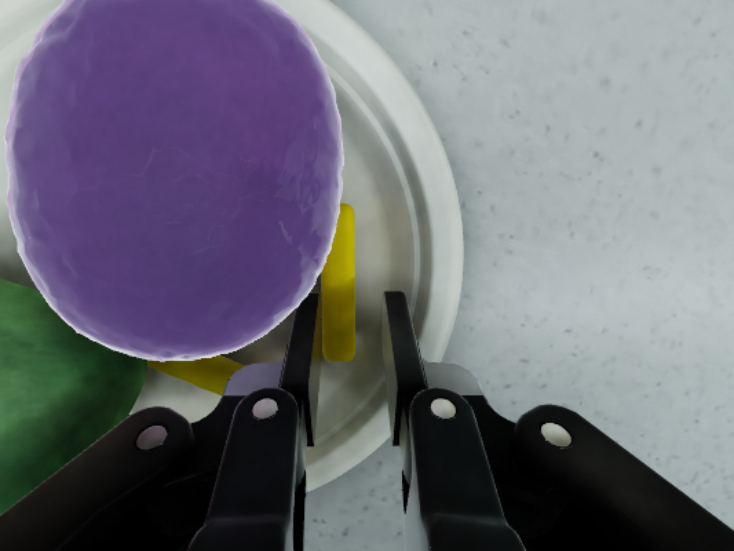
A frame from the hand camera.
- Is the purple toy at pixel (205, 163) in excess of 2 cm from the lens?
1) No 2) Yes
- 2
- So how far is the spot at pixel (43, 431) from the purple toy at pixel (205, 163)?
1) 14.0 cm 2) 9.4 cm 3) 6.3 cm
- 3
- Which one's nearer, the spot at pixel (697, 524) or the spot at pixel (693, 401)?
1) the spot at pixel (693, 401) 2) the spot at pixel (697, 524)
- 2
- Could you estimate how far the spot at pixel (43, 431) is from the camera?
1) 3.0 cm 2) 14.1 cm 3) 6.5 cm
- 3
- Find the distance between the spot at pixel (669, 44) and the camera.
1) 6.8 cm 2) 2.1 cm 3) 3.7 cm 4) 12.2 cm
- 4
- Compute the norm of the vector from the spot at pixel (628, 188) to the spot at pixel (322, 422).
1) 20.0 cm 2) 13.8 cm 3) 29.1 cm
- 2
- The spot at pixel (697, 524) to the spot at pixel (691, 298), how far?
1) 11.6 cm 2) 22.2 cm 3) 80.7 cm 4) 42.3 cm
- 1
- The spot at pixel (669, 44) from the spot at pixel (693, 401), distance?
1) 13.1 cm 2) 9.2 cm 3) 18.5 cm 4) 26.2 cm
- 1
